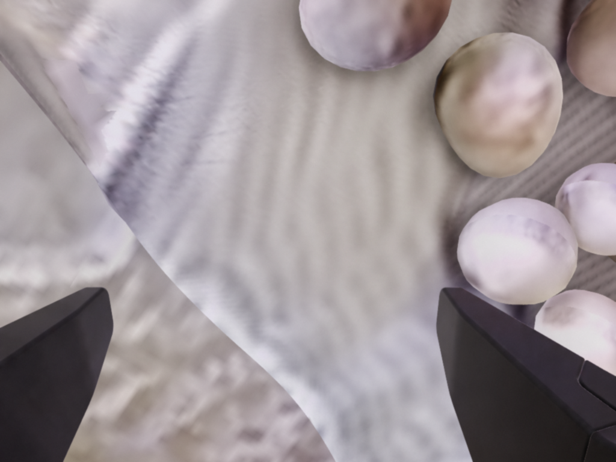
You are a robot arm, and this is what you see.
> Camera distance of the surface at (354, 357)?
I'd say 0.192 meters.
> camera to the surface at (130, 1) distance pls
About 0.160 meters.
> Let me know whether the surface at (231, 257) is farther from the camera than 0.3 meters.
No
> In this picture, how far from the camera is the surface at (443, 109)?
It's about 0.172 meters away.
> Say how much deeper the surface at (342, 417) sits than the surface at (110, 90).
It's 0.038 meters farther away.
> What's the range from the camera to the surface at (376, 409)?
It's 0.199 meters away.
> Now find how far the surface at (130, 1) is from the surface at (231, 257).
~0.080 meters
